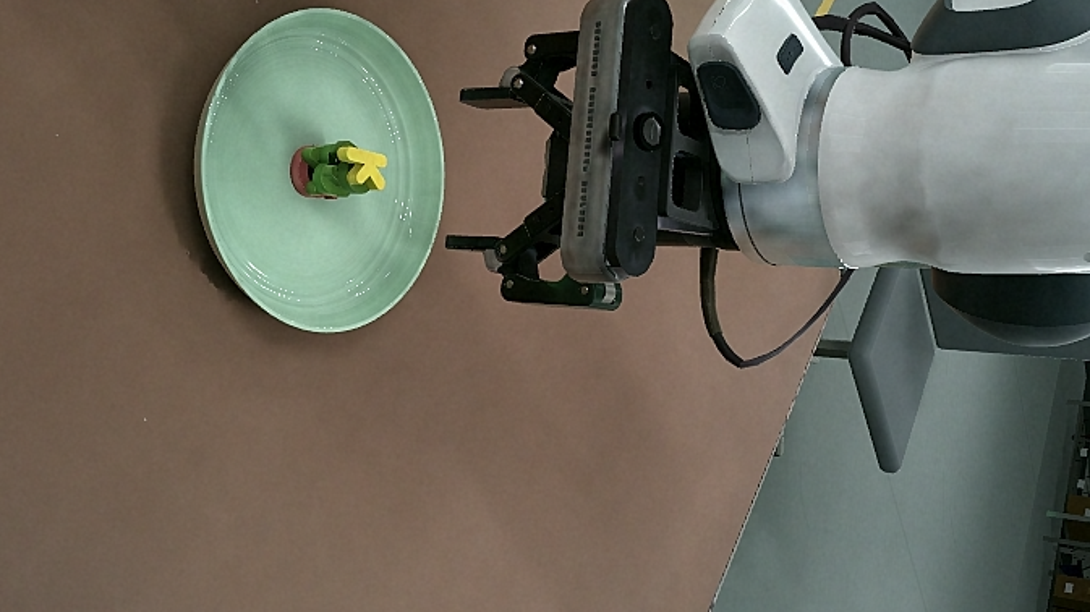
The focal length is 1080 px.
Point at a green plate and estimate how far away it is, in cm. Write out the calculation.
Pixel: (279, 233)
Endpoints: (319, 8), (319, 331)
Size in the image = 331 - 8 = 323 px
Actual size ≈ 19.8 cm
Depth = focal length * actual size / size in the image = 1080 * 19.8 / 323 = 66.2 cm
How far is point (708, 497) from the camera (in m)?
1.176
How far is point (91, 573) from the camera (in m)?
0.559
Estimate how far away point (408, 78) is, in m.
0.723
